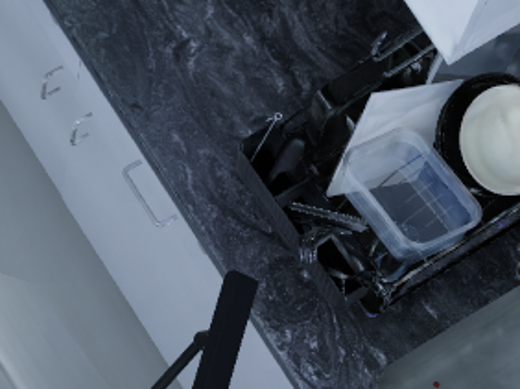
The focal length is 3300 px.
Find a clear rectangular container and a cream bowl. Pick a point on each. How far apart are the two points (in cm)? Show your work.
Clear rectangular container: pixel (388, 163), depth ≈ 455.3 cm
Cream bowl: pixel (511, 131), depth ≈ 456.7 cm
Offset in the image plane ≈ 17.6 cm
Depth offset = 456.7 - 455.3 = 1.4 cm
Total distance = √(offset in the image plane² + depth offset²) = √(17.6² + 1.4²) = 17.7 cm
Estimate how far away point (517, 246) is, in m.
4.657
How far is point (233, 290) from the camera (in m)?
4.137
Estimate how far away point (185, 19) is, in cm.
468.3
